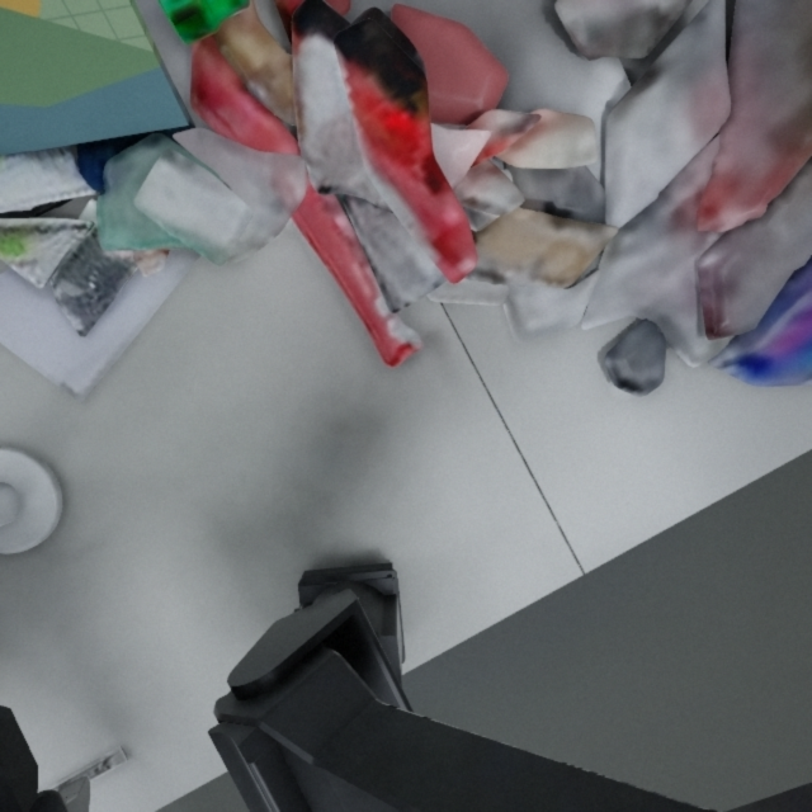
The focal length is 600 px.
Prompt: Measure the width of the red packet near <393, 132> from the image. Say it as you would aloud.
Response: Four centimetres.

Prompt: What's the minimum gripper opening that fits around the pale green packet near <160, 189>? Say it as you would aloud.
Response: Seven centimetres.

Prompt: What's the end-to-end length of the red packet near <393, 132>? Say it as you would aloud.
Response: Fifteen centimetres.

Prompt: How long is it, the pale green packet near <160, 189>? Say it as you would aloud.
Response: Twelve centimetres.

